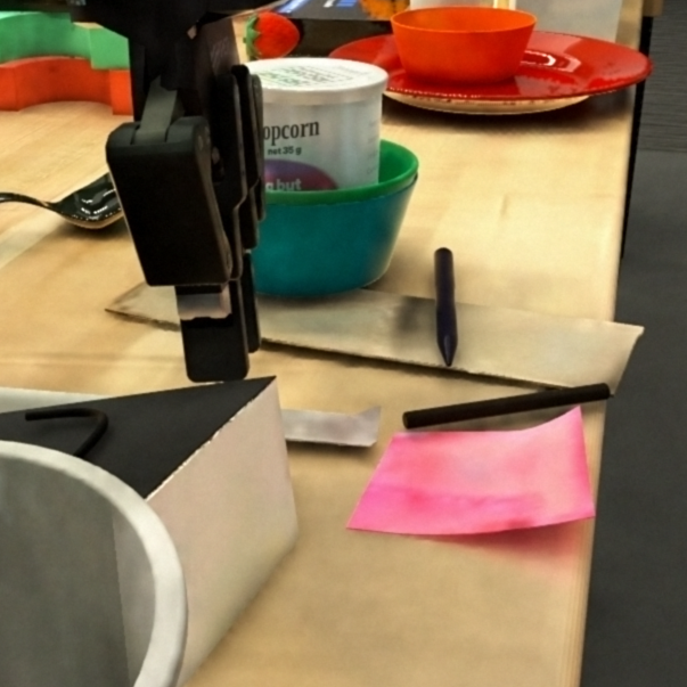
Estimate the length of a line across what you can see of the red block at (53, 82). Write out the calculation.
Physical size ≈ 3.7 cm
Edges: (53, 102), (54, 57)
Size in pixels = sqrt((54 - 53)^2 + (102 - 57)^2) = 45 px
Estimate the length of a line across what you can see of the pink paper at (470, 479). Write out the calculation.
Physical size ≈ 7.6 cm
Edges: (362, 495), (586, 462)
Size in pixels = sqrt((586 - 362)^2 + (495 - 462)^2) = 226 px
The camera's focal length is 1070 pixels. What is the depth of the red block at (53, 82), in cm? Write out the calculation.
Depth = focal length * physical size / size in pixels = 1070 * 3.7 / 45 = 88.0 cm
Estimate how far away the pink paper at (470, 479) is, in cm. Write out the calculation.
Depth = focal length * physical size / size in pixels = 1070 * 7.6 / 226 = 36.0 cm
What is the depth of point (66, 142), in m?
0.783
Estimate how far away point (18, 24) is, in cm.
87.4
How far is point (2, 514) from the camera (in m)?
0.186
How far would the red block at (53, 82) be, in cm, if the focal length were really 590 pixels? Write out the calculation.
Depth = focal length * physical size / size in pixels = 590 * 3.7 / 45 = 48.5 cm
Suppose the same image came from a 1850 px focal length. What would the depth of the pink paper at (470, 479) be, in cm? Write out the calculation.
Depth = focal length * physical size / size in pixels = 1850 * 7.6 / 226 = 62.2 cm
